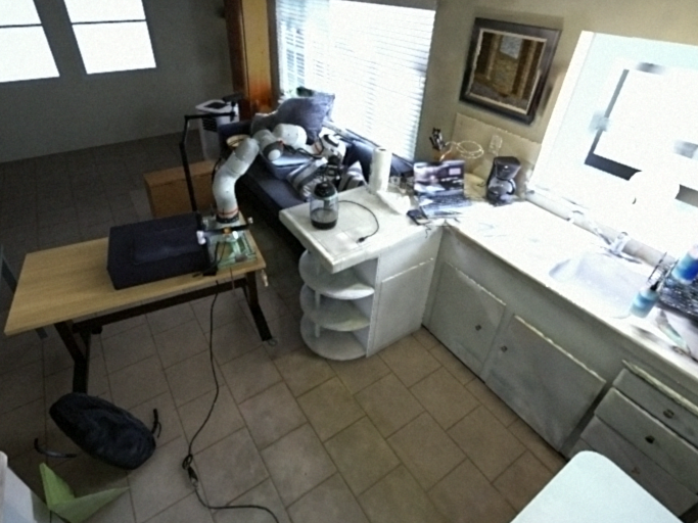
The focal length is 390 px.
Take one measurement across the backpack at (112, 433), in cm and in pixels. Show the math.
Actual size ≈ 50.3 cm
Endpoints: (54, 421), (156, 442)
Size in the image = √((156 − 54)² + (442 − 421)²) = 104 px
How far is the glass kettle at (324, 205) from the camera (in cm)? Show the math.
Actual size ≈ 25.0 cm
Endpoints: (324, 180), (324, 227)
Size in the image = 227 − 180 = 47 px
Distance from the camera = focal length × actual size / size in the image = 390 × 25.0 / 47 = 207.4 cm
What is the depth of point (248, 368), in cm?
246.0
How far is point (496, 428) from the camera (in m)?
2.177
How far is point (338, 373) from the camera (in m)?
2.445
